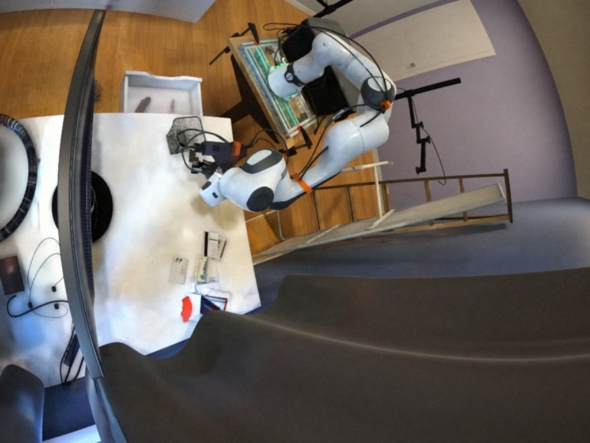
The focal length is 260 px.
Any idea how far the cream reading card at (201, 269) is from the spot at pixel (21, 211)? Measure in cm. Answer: 59.6cm
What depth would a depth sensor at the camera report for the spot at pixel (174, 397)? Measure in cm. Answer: 33.7cm
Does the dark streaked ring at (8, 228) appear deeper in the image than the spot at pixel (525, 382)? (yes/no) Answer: yes
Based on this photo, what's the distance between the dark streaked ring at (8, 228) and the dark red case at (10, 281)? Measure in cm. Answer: 13.5cm
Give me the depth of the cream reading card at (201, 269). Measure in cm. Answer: 80.7cm
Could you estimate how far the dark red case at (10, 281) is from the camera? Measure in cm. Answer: 35.0cm
